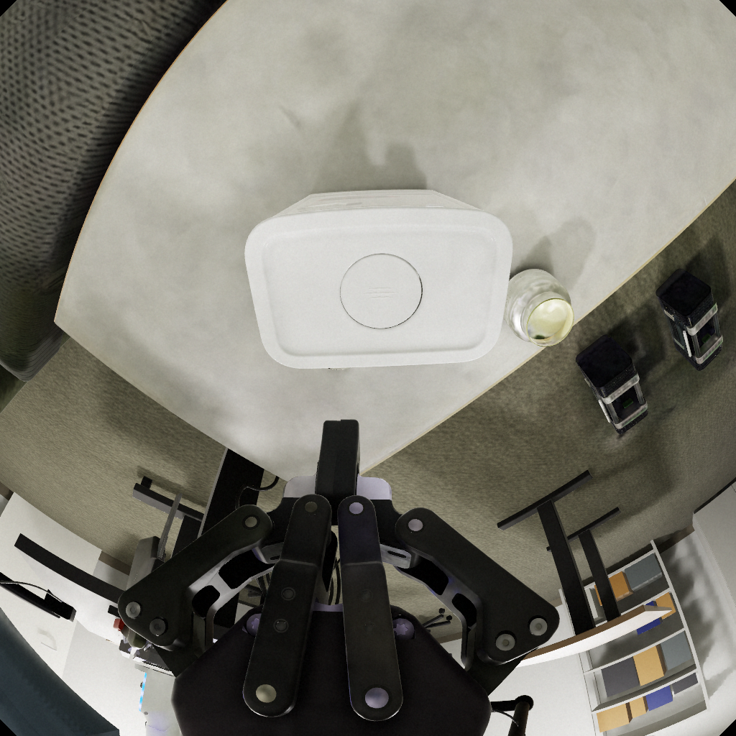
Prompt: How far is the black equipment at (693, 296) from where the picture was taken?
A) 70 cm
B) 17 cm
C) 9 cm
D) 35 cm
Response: A

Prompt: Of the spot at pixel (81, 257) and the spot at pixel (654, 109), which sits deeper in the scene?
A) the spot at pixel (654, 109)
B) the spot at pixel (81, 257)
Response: B

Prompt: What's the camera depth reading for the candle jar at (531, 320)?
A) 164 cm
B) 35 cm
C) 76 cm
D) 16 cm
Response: B

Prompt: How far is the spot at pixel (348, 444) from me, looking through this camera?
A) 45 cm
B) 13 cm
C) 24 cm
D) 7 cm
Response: B

